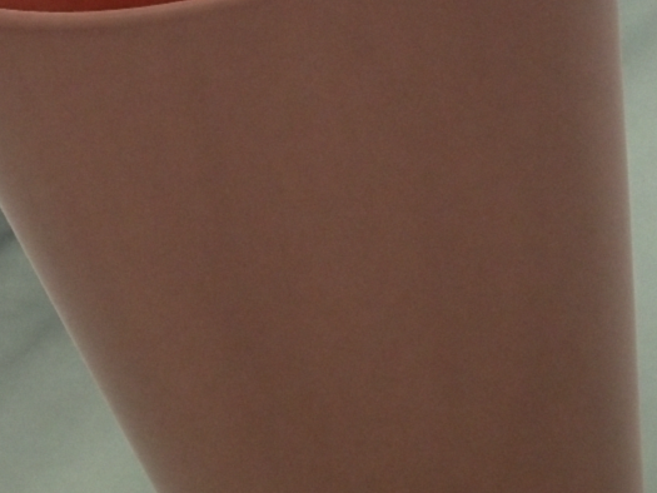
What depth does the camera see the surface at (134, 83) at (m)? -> 0.215 m.
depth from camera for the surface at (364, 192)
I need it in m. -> Around 0.226 m.
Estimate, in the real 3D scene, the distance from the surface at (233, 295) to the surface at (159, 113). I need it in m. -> Close to 0.027 m.
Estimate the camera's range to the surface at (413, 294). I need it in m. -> Roughly 0.237 m from the viewpoint.
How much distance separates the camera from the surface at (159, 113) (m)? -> The depth is 0.217 m.
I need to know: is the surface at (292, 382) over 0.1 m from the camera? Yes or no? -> Yes
